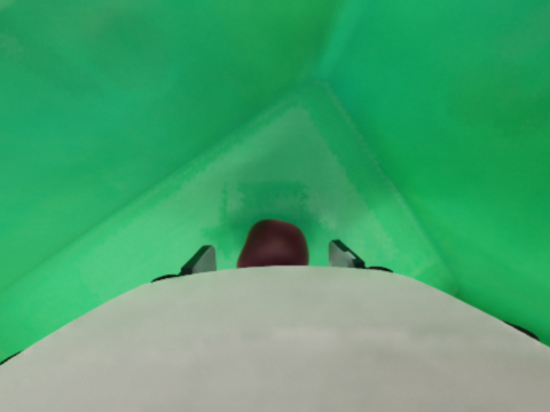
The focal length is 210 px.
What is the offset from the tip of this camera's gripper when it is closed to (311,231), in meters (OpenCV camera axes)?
(0.032, -0.017, 0.029)

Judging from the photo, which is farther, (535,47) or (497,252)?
(497,252)

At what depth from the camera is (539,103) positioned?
8.4 centimetres

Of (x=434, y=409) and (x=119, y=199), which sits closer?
(x=434, y=409)

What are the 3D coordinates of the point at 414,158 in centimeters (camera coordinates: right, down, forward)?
(10.0, -3.4, 15.0)

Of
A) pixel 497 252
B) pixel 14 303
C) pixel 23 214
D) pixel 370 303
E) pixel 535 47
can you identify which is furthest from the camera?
pixel 14 303

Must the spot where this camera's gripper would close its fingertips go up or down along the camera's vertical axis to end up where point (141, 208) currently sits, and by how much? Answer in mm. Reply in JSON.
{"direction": "up", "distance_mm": 37}

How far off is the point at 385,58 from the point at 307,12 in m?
0.052

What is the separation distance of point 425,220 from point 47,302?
0.317 m

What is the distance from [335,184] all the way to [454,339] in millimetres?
153

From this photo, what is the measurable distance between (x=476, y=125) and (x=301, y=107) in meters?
0.113

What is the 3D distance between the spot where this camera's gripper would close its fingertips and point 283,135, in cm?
10.0

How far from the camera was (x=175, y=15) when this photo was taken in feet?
0.246

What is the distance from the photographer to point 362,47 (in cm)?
13.1

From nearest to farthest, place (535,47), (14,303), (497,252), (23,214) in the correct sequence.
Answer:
(535,47) < (23,214) < (497,252) < (14,303)

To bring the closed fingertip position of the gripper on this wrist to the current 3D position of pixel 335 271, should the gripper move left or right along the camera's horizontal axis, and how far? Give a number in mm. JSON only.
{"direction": "right", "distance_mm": 21}

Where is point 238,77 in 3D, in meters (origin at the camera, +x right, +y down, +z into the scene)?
(-0.020, -0.073, 0.121)

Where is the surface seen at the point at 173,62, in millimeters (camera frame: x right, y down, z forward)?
(-42, -60, 89)

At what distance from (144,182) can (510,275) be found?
262 millimetres

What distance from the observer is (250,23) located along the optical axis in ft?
0.313

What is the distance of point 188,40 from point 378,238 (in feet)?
0.619

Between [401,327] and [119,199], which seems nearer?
[401,327]

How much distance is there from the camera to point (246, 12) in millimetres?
90

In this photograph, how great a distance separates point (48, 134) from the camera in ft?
0.277

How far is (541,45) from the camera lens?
75 millimetres

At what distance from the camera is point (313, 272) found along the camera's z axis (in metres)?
0.069

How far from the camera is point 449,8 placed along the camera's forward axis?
0.292 feet
